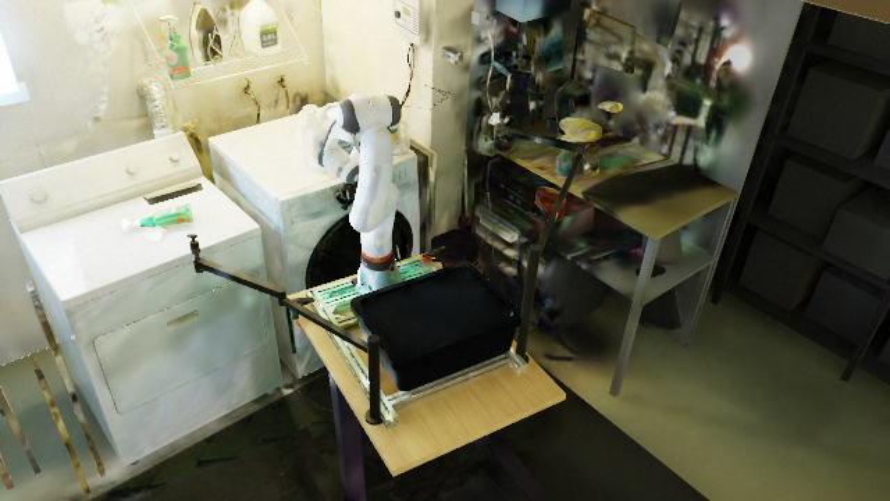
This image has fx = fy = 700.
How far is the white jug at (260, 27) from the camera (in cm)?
323.5
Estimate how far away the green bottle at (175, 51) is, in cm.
283.3
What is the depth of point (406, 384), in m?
2.15
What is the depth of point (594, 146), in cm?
305.6
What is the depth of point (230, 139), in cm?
313.3
